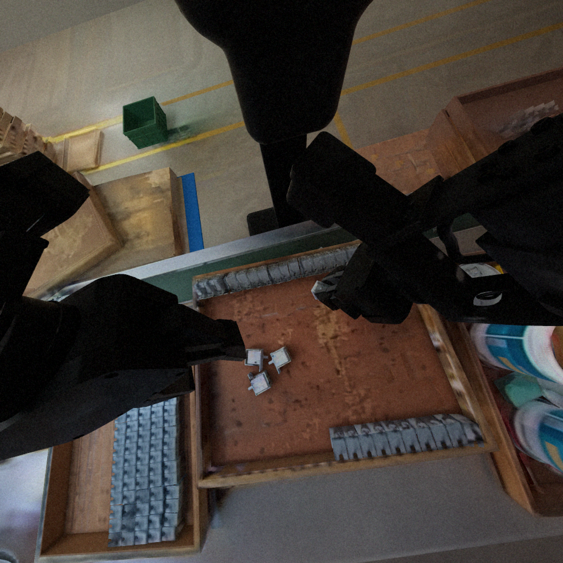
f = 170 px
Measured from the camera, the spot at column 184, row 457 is 41.0 cm away.
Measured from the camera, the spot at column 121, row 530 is 37.0 cm away.
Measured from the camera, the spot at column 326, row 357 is 34.8 cm away.
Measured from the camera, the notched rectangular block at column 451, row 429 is 27.1 cm away.
